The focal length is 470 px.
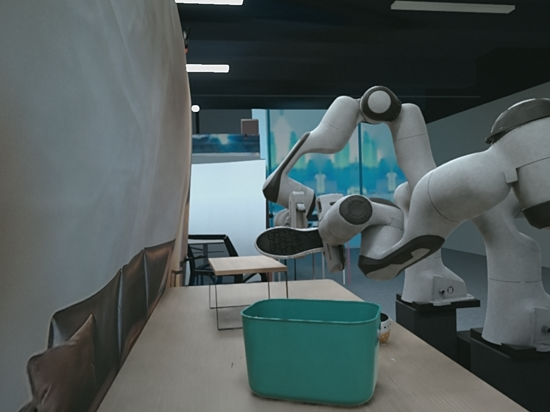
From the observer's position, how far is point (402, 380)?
88.9 centimetres

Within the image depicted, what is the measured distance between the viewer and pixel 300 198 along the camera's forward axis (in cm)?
139.8

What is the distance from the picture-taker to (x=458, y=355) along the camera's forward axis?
1.47 meters

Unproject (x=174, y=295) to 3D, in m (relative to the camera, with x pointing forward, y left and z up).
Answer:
(1.772, 0.381, -0.339)

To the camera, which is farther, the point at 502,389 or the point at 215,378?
the point at 502,389

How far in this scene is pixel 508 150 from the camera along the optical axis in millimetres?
760

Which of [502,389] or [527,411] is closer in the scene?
[527,411]

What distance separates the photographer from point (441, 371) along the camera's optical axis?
3.050 feet

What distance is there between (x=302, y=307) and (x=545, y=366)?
1.811 ft

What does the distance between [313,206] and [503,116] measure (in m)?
0.83

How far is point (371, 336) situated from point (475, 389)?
23.7cm

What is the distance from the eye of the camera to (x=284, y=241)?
48.82 inches

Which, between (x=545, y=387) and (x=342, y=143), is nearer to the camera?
(x=545, y=387)

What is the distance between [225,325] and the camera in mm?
1326

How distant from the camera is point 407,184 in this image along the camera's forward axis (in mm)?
1532

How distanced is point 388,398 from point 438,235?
0.31 metres

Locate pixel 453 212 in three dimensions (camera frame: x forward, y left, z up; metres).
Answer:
(0.813, -0.310, -0.011)
